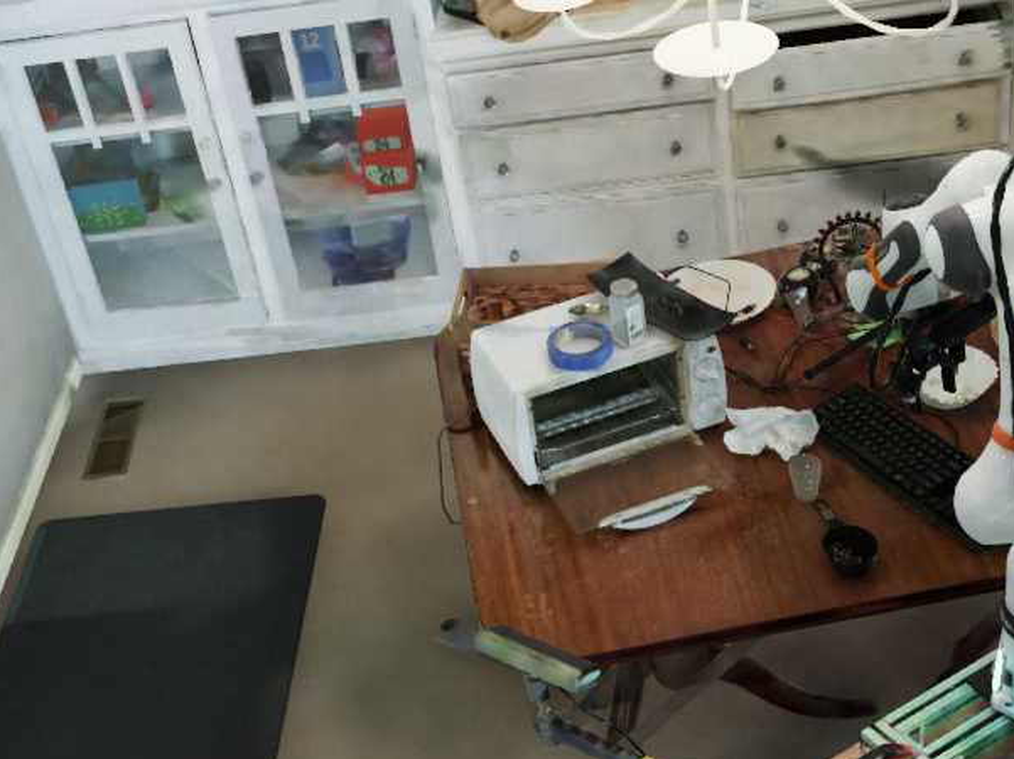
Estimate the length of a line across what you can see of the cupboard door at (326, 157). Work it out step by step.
Actual size ≈ 49.4 cm
Opposite edges: (248, 172), (436, 138)
Size in the image = √((436 − 248)² + (172 − 138)²) = 191 px
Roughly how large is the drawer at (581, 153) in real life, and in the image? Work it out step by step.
Actual size ≈ 63.8 cm
Opposite edges: (464, 168), (716, 136)
Size in the image = √((716 − 464)² + (168 − 136)²) = 254 px
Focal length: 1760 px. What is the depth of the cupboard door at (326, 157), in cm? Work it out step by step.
Depth = focal length × actual size ÷ size in the image = 1760 × 49.4 ÷ 191 = 455.2 cm
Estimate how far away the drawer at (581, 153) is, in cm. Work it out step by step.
Depth = focal length × actual size ÷ size in the image = 1760 × 63.8 ÷ 254 = 442.1 cm
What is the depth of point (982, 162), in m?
2.21
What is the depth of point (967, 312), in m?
2.64
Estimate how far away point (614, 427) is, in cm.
300.2
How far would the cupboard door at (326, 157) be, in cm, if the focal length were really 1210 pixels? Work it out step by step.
Depth = focal length × actual size ÷ size in the image = 1210 × 49.4 ÷ 191 = 313.0 cm
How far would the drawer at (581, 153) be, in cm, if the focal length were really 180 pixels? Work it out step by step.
Depth = focal length × actual size ÷ size in the image = 180 × 63.8 ÷ 254 = 45.2 cm
